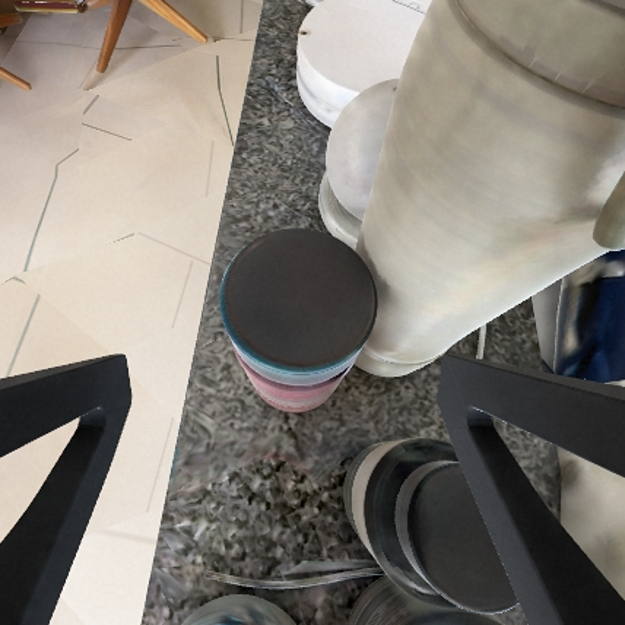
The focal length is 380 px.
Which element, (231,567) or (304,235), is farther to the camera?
(231,567)

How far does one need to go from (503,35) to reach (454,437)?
0.08 metres

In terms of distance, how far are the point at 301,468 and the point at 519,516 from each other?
0.662 feet

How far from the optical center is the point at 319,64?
320 millimetres

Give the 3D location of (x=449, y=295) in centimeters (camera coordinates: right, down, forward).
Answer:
(4.5, -0.7, 13.7)

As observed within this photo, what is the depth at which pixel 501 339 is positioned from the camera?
301 mm

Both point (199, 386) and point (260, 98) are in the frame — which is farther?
point (260, 98)

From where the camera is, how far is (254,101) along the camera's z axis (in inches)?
14.56

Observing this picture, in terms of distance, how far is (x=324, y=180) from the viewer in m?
0.32

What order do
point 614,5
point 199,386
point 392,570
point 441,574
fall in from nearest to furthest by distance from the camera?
1. point 614,5
2. point 441,574
3. point 392,570
4. point 199,386

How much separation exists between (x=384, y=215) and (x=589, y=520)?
0.23 metres

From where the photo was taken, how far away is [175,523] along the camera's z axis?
24.3 cm

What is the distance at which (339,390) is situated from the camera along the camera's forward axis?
0.917ft

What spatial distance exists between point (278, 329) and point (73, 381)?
0.276 feet

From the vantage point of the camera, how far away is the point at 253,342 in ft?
0.47

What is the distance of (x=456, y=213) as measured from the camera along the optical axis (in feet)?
0.33

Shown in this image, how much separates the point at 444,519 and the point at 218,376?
178 mm

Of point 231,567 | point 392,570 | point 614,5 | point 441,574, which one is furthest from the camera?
point 231,567

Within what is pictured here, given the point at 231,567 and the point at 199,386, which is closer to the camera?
the point at 231,567

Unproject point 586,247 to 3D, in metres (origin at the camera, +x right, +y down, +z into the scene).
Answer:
(0.065, -0.017, 0.099)

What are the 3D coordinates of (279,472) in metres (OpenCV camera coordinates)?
(-0.027, 0.105, 0.259)

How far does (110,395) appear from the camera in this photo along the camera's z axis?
0.08 m

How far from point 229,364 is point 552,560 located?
0.766 feet
